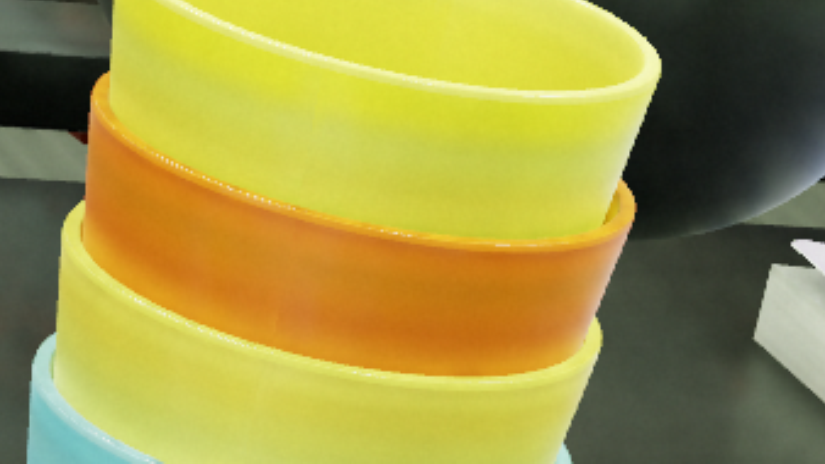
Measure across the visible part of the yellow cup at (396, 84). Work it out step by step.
Real size: about 7.3 cm
Edges: (112, 21), (634, 137)
Apparent size = sqrt((634 - 112)^2 + (137 - 21)^2) = 535 px
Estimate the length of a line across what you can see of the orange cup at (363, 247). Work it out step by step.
Real size: about 7.3 cm
Edges: (85, 189), (602, 297)
Apparent size = sqrt((602 - 85)^2 + (297 - 189)^2) = 528 px
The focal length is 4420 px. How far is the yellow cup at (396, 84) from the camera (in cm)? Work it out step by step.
Depth = focal length * real size / apparent size = 4420 * 7.3 / 535 = 60.3 cm
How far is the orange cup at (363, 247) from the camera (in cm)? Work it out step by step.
Depth = focal length * real size / apparent size = 4420 * 7.3 / 528 = 61.1 cm
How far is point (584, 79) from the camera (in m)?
0.64
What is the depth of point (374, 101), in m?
0.58
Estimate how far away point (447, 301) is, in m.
0.59
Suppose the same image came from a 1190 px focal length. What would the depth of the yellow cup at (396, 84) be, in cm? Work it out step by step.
Depth = focal length * real size / apparent size = 1190 * 7.3 / 535 = 16.2 cm
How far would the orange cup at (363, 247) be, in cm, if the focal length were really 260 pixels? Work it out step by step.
Depth = focal length * real size / apparent size = 260 * 7.3 / 528 = 3.6 cm
